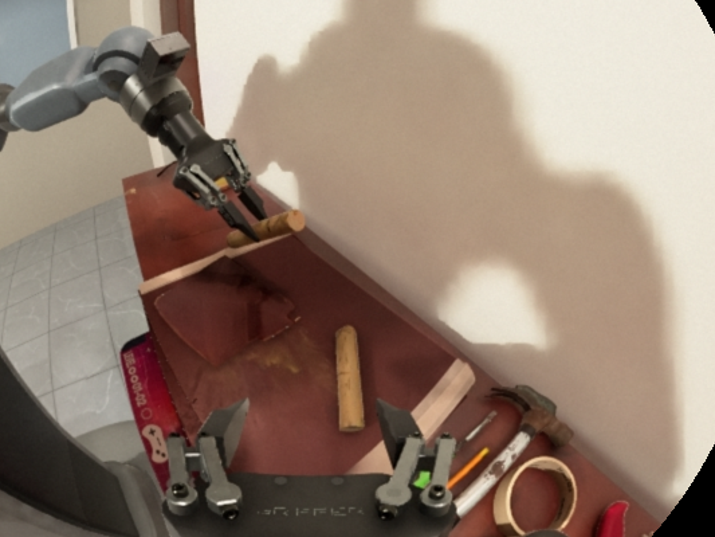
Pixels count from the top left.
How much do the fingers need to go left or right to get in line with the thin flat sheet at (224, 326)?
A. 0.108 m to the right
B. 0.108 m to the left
B
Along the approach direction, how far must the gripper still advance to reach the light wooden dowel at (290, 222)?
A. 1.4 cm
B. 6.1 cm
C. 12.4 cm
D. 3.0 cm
C
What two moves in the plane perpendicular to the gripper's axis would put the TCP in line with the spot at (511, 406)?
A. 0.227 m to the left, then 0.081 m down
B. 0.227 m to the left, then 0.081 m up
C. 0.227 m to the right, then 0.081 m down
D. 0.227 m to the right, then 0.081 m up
C
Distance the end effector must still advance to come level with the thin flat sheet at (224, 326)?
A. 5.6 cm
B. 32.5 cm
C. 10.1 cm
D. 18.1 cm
D
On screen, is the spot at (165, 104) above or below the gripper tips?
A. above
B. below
A
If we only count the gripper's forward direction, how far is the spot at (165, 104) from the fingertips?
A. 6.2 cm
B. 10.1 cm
B
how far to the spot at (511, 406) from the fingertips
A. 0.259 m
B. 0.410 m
A
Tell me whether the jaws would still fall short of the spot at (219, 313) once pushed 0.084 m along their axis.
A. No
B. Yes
B
